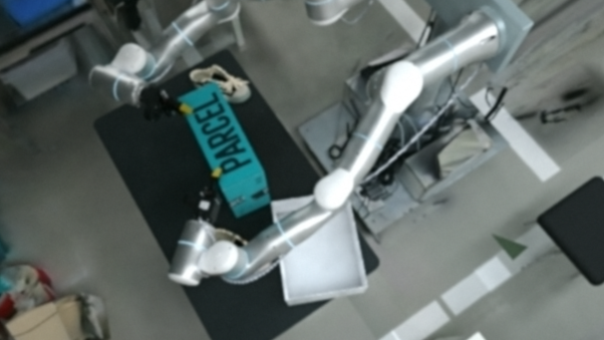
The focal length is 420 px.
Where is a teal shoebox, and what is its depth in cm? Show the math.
Position in the image: (215, 112)
Edges: (197, 89), (256, 208)
Size in pixels = √((256 − 197)² + (208 − 89)²) = 133 px
True size ≈ 48.3 cm
Depth = focal length × true size ÷ size in pixels = 420 × 48.3 ÷ 133 = 152.5 cm
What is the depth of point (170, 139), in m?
1.814
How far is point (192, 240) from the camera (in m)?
1.306
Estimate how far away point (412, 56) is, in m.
1.335
